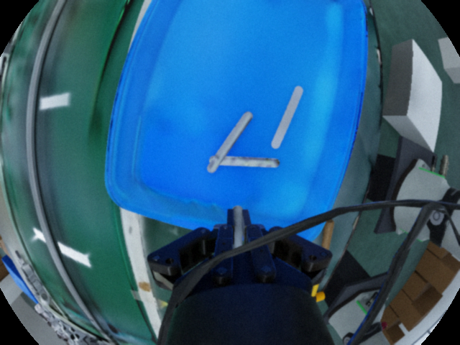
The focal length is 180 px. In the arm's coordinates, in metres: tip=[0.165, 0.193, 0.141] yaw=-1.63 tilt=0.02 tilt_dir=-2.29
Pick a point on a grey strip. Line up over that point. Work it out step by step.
Grey strip: pixel (249, 162)
Spot straight below the gripper: (234, 194)
Offset right in the image ≈ 0.020 m
Offset up in the image ≈ 0.049 m
Image right, in the arm's axes = (cos(yaw), sin(yaw)) = (cos(-1.63), sin(-1.63)) = (-0.059, -0.998)
Image up, in the arm's axes = (-sin(yaw), cos(yaw)) = (0.998, -0.059)
Move = offset right · image right + offset up · image up = 0.020 · (-0.059, -0.998) + 0.049 · (0.998, -0.059) = (0.048, -0.023) m
Target = tip + move = (0.165, 0.193) + (0.048, -0.023) = (0.213, 0.170) m
Length of the move = √(0.048² + (-0.023)²) = 0.053 m
Lined up before moving (within 0.02 m)? 0.053 ≥ 0.02, so no
